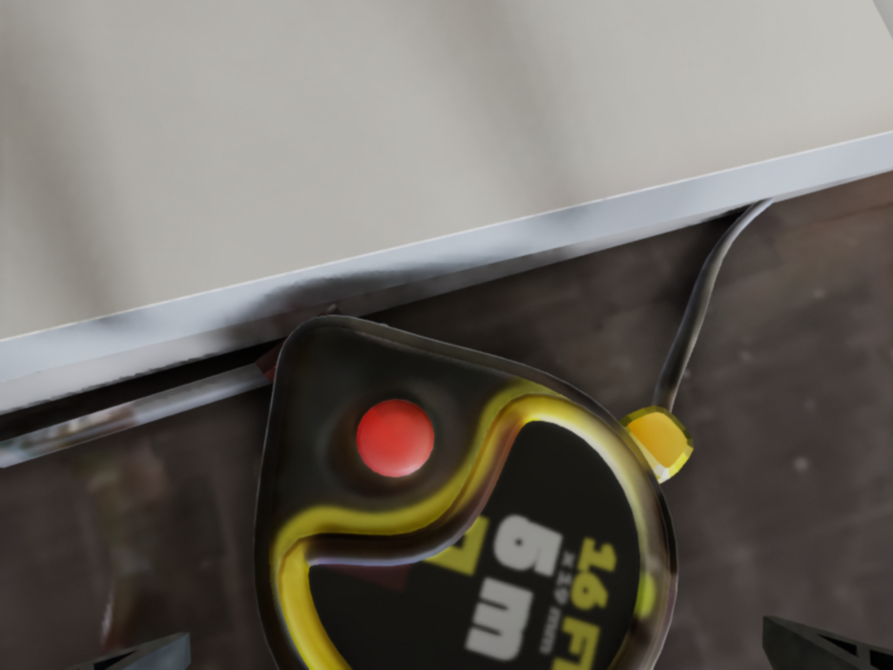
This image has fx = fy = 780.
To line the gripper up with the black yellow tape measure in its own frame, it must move 1 cm up.
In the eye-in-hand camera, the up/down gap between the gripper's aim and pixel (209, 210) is 6 cm up.
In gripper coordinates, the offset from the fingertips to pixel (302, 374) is 3 cm to the left, 3 cm up and 3 cm forward.
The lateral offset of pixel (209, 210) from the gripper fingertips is 5 cm to the left.
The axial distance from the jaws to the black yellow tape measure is 2 cm.
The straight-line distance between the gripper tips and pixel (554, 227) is 7 cm.
